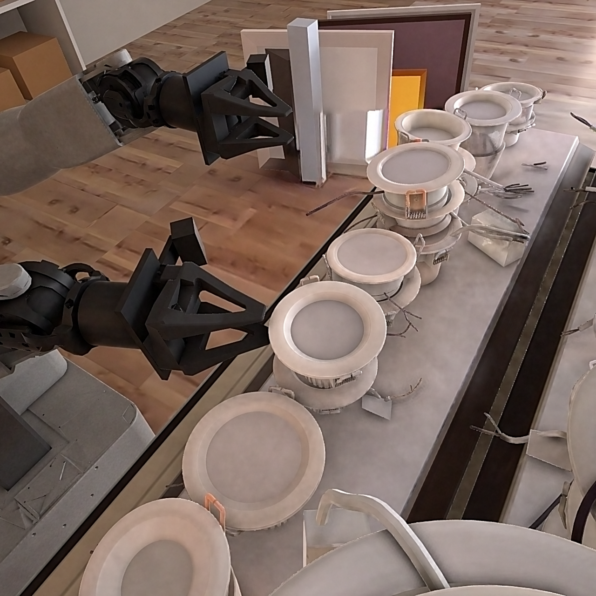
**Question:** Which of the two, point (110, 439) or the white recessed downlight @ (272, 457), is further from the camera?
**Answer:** Point (110, 439)

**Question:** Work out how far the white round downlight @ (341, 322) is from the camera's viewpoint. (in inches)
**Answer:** 15.7 inches

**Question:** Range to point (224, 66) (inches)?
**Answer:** 20.9 inches

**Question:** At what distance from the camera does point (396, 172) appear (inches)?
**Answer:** 19.4 inches

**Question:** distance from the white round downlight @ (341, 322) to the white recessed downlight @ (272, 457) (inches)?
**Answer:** 4.6 inches

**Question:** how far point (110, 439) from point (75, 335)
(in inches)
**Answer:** 33.6 inches

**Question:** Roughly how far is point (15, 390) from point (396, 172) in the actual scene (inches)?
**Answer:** 43.9 inches

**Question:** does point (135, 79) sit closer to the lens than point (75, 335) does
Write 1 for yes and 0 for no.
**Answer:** 0

